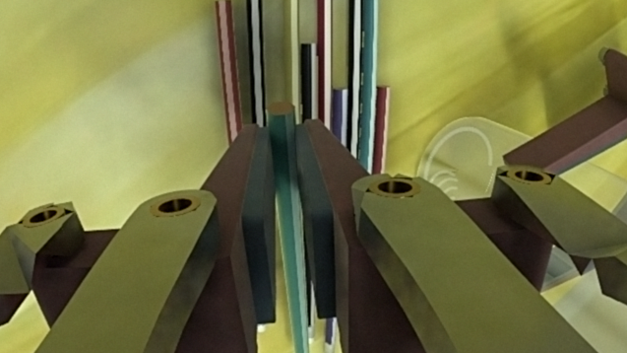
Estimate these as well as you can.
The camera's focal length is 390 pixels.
What forward distance along the tool axis separates the fingertips from the red striped pencil at 326,43?
7.5 cm or so.
In this image, is the yellow pencil at 294,72 less than 4 cm from the tips of the fingers?
no
Compared with the jaws, is the black pencil at 355,105 on the left or the right?
For the black pencil at 355,105, it's right.
How far should I advance the hand so its fingertips are level with the black pencil at 355,105?
Approx. 8.1 cm.
What's the horizontal offset of the red striped pencil at 326,43 from the tool tip in this view?
2.0 cm right, approximately.
Homework: in the wrist camera image, how far above or below the gripper axis is the red striped pencil at 326,43?
Moving 3.2 cm up aligns it.
